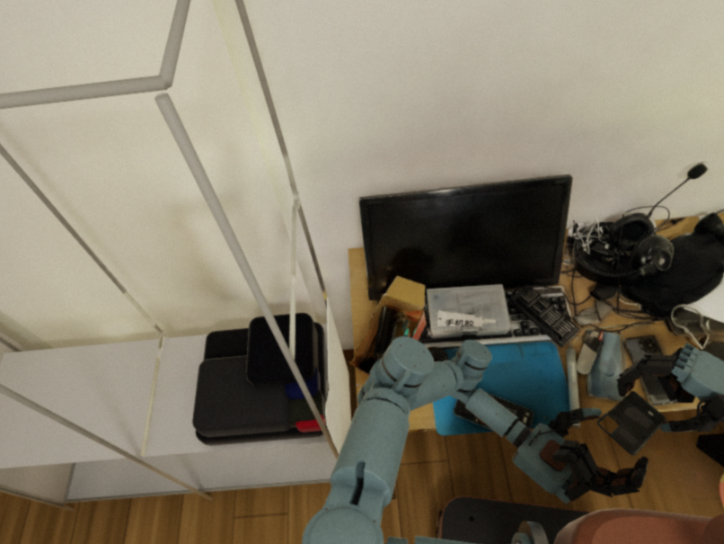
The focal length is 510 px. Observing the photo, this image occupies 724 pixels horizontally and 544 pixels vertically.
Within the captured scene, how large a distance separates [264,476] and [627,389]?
4.144ft

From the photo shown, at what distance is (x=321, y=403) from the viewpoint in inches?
49.57

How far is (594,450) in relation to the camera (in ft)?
5.88

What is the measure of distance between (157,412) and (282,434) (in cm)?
38.9

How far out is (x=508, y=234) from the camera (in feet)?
3.95

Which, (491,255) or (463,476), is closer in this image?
(491,255)

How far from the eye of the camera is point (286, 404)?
124.1 cm

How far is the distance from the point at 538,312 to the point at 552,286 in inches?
4.69

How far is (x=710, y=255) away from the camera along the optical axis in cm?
123.5

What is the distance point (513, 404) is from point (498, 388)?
4.7cm

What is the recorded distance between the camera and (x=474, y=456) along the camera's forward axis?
5.939 feet

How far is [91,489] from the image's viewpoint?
5.861 ft

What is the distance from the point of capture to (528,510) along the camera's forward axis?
1.46 m

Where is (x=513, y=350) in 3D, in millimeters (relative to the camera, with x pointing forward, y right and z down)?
(1216, 359, 186)

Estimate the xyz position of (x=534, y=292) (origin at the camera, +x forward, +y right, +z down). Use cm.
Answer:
(124.5, 41.9, 5.0)

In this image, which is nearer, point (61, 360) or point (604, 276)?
point (604, 276)

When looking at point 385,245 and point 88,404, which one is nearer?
point 385,245
